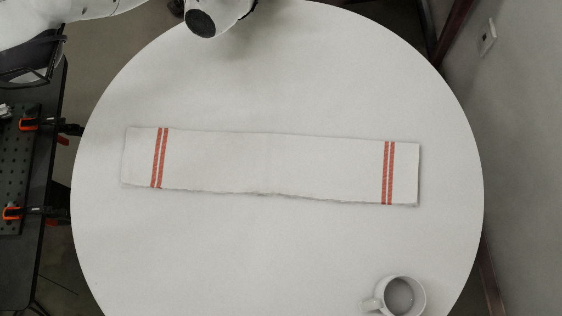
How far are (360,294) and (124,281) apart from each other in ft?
1.624

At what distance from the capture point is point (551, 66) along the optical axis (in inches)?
43.36

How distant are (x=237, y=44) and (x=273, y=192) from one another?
37.9 centimetres

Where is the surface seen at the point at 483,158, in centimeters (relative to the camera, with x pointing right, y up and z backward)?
(68.0, -0.1, -154.0)

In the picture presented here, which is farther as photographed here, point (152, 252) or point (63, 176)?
point (63, 176)

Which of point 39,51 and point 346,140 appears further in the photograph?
point 346,140

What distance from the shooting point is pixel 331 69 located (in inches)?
42.72

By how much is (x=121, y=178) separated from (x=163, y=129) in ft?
0.472

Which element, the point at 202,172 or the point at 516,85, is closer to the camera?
the point at 202,172

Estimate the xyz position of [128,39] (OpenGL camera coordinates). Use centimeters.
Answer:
(-65.5, 50.9, -197.4)

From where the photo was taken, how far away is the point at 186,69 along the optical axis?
3.609 feet

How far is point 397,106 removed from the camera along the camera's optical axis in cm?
105.3

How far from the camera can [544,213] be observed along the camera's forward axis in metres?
1.220

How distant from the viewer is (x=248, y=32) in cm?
112.1

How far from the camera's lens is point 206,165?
1.028m

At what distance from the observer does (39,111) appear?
1.068 m

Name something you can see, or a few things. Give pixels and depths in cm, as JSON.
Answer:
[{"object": "white mug", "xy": [391, 292], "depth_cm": 93.5}, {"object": "white kitchen towel", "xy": [189, 161], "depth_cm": 103.1}]

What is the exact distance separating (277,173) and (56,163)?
1.207 m
